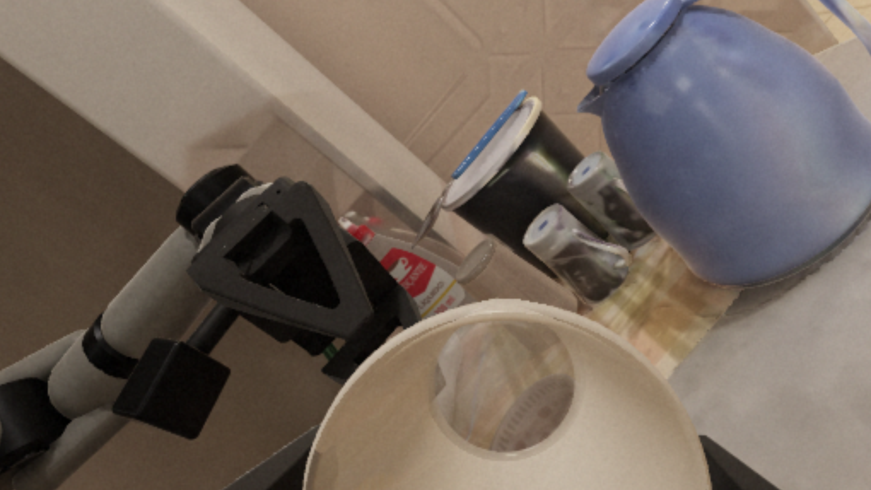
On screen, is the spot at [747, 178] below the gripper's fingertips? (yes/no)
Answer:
No.
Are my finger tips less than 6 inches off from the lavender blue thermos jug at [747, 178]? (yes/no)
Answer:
No.
